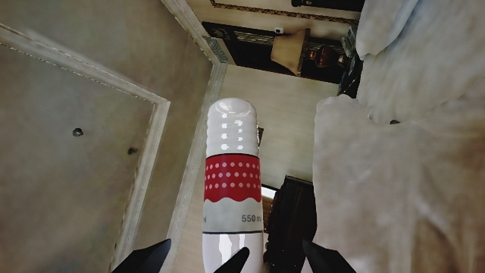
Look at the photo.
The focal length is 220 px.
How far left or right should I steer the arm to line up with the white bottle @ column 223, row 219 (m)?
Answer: Estimate: 0.013 m left.
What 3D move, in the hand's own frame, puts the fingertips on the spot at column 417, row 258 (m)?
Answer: It's 0.190 m right, 0.046 m down and 0.054 m forward.
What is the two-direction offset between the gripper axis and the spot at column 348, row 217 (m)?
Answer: You'd move 0.233 m right and 0.082 m down.
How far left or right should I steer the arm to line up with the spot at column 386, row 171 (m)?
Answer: Estimate: 0.288 m right.
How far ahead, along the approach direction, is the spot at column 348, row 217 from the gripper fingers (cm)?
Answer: Looks like 29.2 cm.
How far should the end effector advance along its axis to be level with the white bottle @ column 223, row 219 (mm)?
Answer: 24 mm from the fingertips.
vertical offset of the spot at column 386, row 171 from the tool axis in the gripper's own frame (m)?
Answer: Go 0.021 m up.
